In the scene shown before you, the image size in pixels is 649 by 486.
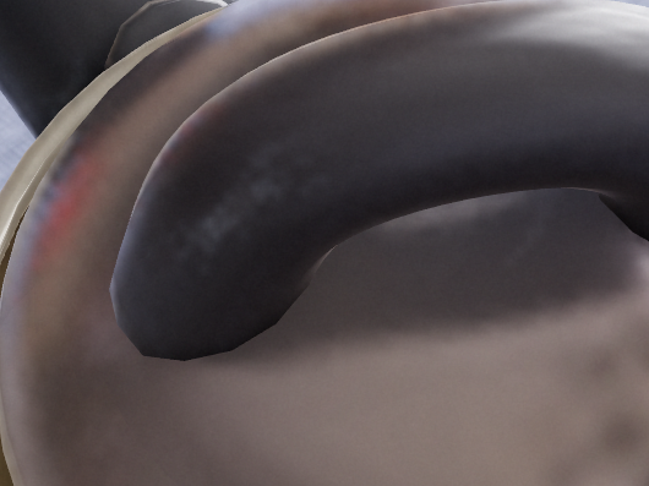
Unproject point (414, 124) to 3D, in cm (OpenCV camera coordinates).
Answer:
(0.8, -1.1, 38.8)

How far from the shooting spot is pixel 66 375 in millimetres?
411

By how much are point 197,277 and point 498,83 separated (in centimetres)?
3.3

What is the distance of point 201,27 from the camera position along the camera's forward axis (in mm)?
440

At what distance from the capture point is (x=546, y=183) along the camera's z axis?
0.395 m

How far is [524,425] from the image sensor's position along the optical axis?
397 mm

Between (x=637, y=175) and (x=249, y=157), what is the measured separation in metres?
0.036

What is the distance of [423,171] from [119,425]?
40 mm

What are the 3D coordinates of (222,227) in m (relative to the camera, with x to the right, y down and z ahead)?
(-0.009, -0.001, 0.392)

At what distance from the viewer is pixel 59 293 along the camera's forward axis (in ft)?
1.367

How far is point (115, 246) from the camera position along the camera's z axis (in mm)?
414

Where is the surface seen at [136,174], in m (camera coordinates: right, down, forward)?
(-0.018, -0.007, 0.419)

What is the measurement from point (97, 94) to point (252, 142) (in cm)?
6.4

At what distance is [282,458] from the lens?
1.301 ft

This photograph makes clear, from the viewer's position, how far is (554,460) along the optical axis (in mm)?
396

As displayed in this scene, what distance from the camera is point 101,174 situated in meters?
0.423

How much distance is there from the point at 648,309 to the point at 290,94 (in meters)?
0.041

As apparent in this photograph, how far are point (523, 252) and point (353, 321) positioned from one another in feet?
0.058
